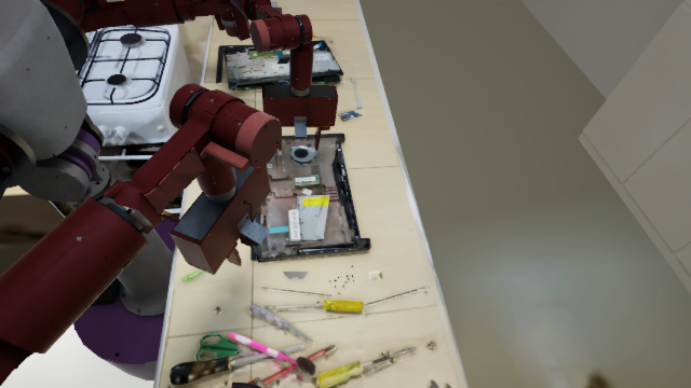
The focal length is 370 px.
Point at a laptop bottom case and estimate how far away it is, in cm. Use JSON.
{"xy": [326, 158], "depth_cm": 101.3}
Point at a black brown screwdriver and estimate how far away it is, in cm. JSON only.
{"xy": [198, 371], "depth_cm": 65.3}
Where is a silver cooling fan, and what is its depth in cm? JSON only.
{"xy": [299, 151], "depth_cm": 101.3}
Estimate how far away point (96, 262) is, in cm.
28.0
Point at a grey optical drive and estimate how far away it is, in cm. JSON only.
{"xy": [302, 219], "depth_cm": 87.7}
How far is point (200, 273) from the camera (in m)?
0.790
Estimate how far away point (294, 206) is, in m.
0.910
